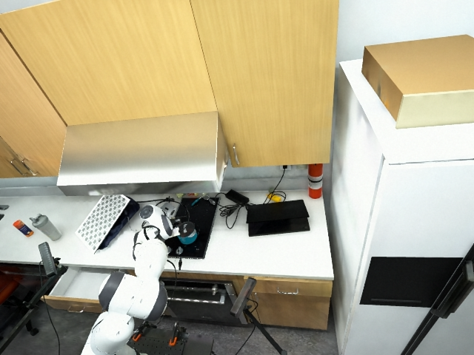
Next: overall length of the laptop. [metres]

0.36 meters

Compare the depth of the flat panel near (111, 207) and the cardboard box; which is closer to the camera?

the cardboard box

